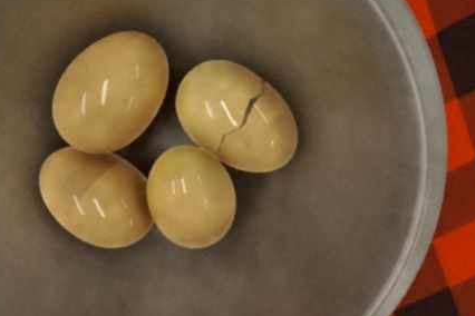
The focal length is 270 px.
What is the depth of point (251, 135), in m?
0.116
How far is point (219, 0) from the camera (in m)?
0.111
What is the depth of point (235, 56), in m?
0.136
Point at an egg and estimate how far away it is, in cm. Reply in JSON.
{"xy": [193, 179], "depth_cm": 11.3}
